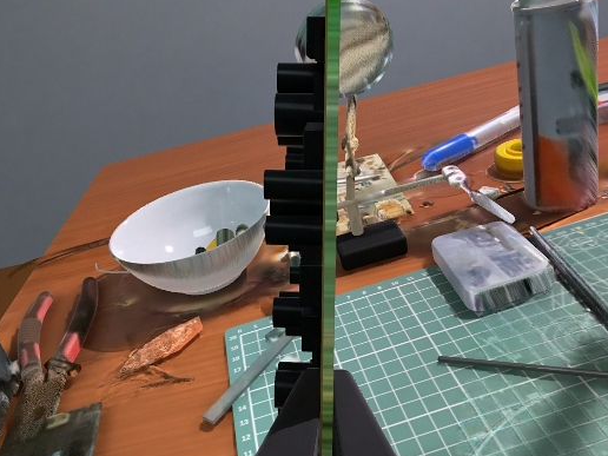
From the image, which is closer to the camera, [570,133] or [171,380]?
[171,380]

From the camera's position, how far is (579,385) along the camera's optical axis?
256mm

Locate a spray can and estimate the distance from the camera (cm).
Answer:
[552,138], 36.1 cm

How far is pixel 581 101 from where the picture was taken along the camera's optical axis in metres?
0.348

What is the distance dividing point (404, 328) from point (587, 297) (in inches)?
3.73

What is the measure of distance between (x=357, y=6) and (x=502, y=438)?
230 mm

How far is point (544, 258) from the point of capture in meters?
0.320

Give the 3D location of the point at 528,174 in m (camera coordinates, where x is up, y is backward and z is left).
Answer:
(0.036, -0.389, -0.150)

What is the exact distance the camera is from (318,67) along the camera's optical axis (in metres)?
0.130

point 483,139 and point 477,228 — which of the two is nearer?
point 477,228

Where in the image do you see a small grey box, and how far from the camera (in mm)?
[473,269], 326 mm

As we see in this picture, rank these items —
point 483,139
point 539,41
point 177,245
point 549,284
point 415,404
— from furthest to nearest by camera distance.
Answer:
point 483,139, point 177,245, point 539,41, point 549,284, point 415,404

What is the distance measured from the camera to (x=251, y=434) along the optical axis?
27.5 cm

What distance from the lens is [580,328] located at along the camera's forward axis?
0.940 ft

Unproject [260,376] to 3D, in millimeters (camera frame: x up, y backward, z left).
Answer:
(-79, -309, 23)

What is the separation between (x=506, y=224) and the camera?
0.359m

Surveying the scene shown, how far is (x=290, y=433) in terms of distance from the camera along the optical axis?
80 millimetres

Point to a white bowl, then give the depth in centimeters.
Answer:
[169,245], 43.7 centimeters

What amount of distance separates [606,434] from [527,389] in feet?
0.119

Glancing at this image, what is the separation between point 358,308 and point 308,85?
227 millimetres
